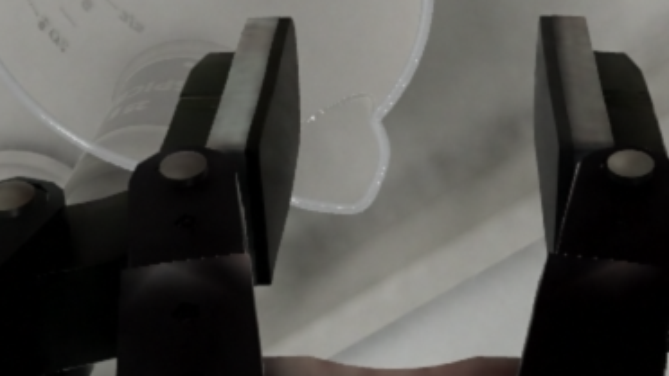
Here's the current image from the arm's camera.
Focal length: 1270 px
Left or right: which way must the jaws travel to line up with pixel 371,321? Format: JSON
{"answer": "left"}
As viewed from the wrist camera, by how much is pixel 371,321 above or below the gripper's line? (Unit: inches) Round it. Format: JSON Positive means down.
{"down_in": 5}
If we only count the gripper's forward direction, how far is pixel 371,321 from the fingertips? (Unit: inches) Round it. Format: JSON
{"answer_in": 4}
